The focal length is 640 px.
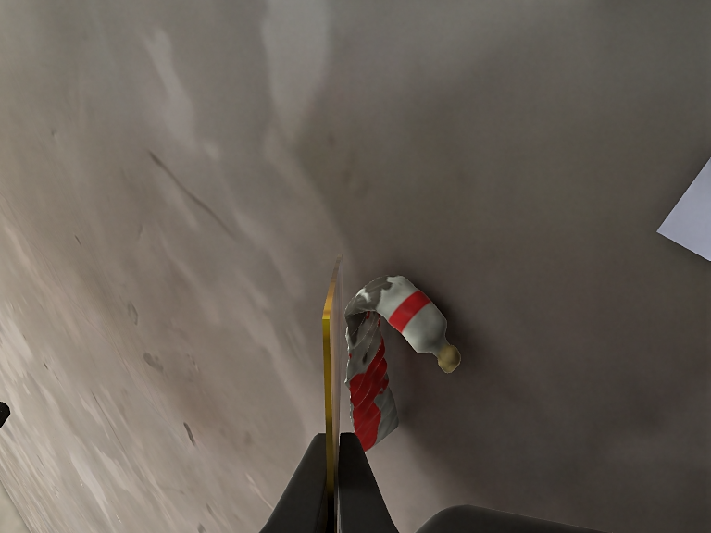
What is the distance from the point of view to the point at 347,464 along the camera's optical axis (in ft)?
0.368

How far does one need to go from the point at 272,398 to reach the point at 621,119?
1.152ft

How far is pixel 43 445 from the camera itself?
154.0cm

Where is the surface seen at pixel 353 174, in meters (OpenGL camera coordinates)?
(-0.001, 0.045, -0.312)

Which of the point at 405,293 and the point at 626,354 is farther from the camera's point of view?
the point at 405,293

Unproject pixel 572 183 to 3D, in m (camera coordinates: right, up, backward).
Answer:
(0.077, 0.029, -0.229)

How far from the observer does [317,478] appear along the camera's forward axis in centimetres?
10.7

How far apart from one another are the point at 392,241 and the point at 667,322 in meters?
0.129

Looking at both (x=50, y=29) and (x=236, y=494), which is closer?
(x=50, y=29)

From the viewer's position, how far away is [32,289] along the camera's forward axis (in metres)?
0.915

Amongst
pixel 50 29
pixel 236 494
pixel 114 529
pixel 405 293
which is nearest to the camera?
pixel 405 293

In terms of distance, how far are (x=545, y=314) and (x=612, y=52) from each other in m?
0.107

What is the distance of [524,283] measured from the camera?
26.4 centimetres

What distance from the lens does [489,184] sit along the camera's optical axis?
255mm

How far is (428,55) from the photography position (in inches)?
9.84

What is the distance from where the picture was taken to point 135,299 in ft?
2.025

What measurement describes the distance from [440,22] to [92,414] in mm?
922
